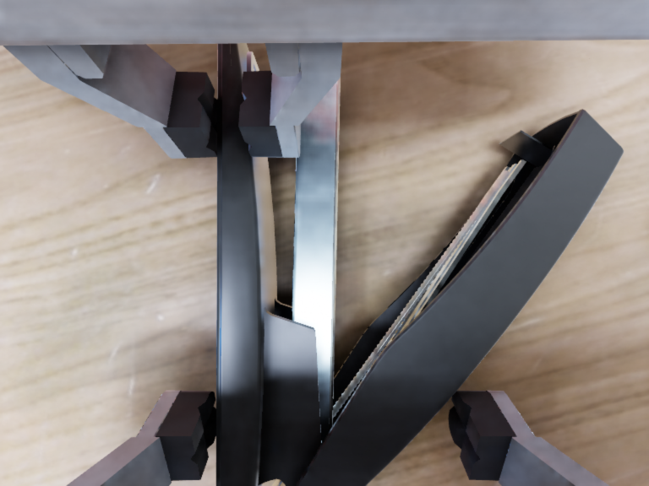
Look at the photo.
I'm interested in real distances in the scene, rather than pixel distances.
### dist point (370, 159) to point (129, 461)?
about 0.122 m

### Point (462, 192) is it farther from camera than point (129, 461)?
yep

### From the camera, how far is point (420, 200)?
about 0.129 m

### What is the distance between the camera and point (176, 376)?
about 0.129 m

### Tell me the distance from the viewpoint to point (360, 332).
about 0.128 m

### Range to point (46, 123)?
about 0.132 m

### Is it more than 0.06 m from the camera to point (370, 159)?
yep

